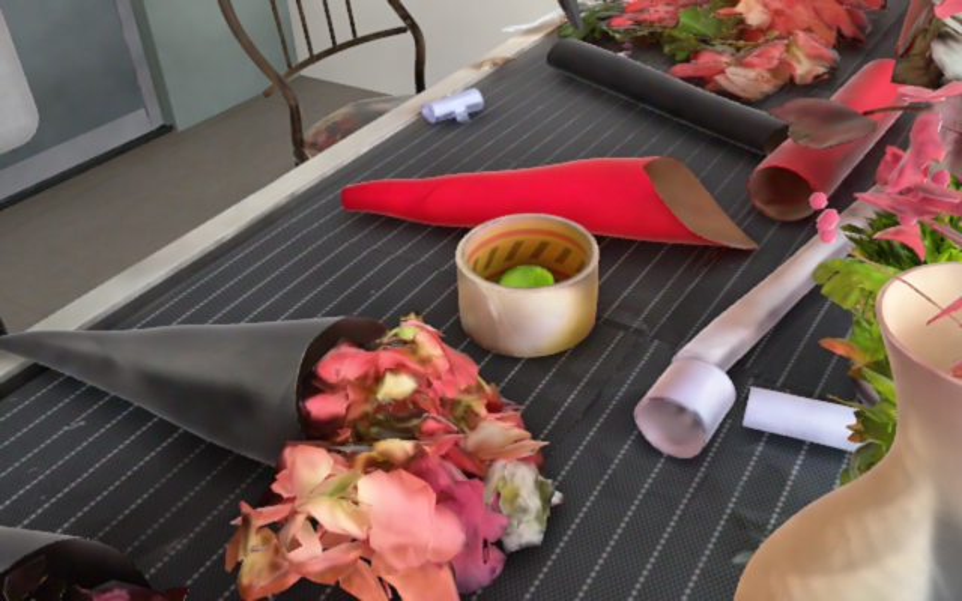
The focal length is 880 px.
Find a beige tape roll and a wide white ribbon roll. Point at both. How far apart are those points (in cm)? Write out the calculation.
Beige tape roll: pixel (552, 241), depth ≈ 56.4 cm
Wide white ribbon roll: pixel (668, 406), depth ≈ 47.1 cm
Difference in the image plane ≈ 10.9 cm
Depth difference = 56.4 - 47.1 = 9.3 cm
Distance = √(difference in the image plane² + depth difference²) = √(10.9² + 9.3²) = 14.3 cm
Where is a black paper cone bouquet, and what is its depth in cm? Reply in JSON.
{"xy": [432, 501], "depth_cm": 33.6}
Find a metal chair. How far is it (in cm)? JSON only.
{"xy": [352, 114], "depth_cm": 169.2}
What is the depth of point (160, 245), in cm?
229.5
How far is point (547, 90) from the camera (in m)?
0.86
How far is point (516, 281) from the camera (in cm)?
56.3
